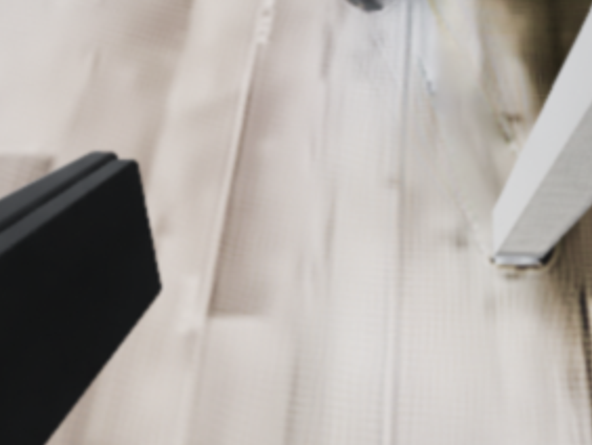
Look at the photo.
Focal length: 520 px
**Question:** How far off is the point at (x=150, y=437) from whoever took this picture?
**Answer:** 0.546 m.

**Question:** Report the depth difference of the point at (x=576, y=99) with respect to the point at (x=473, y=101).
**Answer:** -0.319 m.

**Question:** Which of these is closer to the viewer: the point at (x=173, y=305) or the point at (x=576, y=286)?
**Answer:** The point at (x=576, y=286).

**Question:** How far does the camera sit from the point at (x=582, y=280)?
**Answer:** 0.507 m.

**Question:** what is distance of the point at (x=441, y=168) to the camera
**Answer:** 0.580 m.

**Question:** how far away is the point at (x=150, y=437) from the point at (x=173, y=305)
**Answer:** 0.127 m.

